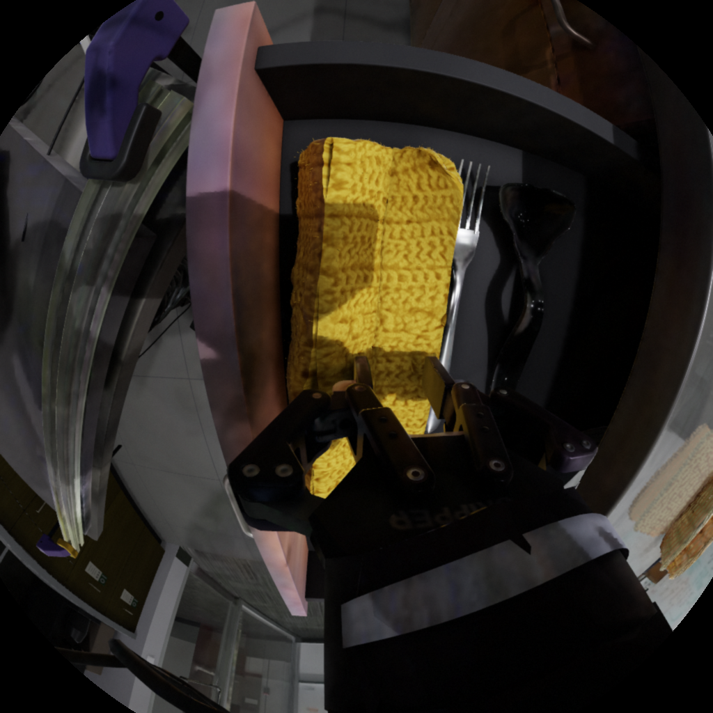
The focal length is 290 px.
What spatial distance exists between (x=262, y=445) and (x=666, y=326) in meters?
0.199

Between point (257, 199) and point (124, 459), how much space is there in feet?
6.257

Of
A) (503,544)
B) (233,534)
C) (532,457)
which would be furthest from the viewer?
(233,534)

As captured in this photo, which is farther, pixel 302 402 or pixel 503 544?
pixel 302 402

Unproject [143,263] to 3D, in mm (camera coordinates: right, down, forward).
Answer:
(-118, -51, 123)

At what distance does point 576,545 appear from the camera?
0.029 meters

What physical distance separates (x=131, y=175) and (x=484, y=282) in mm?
209

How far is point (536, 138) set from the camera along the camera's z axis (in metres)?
0.119

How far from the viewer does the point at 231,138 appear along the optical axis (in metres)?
0.077

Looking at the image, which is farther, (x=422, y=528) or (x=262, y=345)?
(x=262, y=345)

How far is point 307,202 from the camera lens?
5.44 inches

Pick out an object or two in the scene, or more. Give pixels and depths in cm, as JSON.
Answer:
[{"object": "black utensil", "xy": [529, 211], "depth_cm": 16.0}, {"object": "silver fork", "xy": [466, 246], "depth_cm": 17.3}]

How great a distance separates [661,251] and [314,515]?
202 mm

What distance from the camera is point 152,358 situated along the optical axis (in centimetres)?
102.6

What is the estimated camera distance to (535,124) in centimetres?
10.2

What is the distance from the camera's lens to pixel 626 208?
0.156 meters

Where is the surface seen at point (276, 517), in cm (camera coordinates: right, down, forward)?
(-2.4, 4.9, 7.6)

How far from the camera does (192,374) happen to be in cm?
106.3
